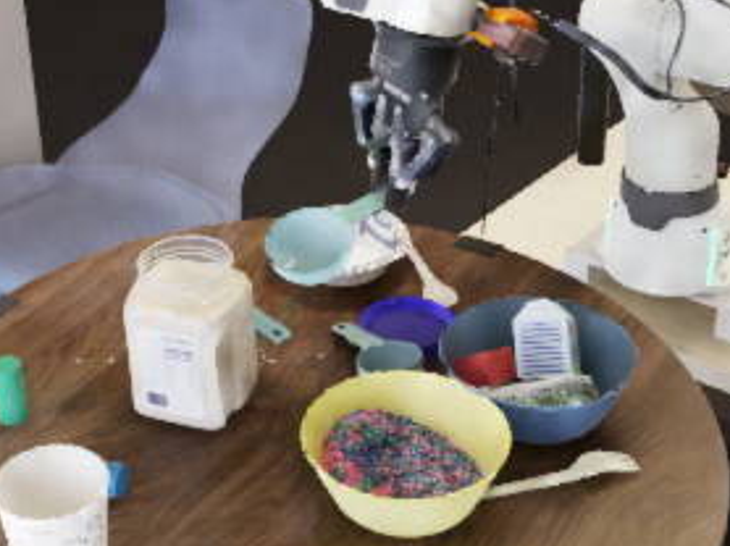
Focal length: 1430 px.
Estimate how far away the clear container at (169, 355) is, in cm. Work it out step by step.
Physical span ≈ 17.7 cm
Edges: (184, 236), (196, 427)
Span in the image = sqrt((196 - 184)^2 + (427 - 236)^2) = 191 px
Depth = focal length * physical span / span in the image = 1430 * 17.7 / 191 = 132.5 cm
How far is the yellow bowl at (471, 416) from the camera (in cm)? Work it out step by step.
Physical span ≈ 16.8 cm
Edges: (305, 452), (509, 452)
Span in the image = 509 - 305 = 204 px
Depth = focal length * physical span / span in the image = 1430 * 16.8 / 204 = 117.8 cm
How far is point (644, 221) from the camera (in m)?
1.807
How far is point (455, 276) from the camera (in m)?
1.533
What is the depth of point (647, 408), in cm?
131.1
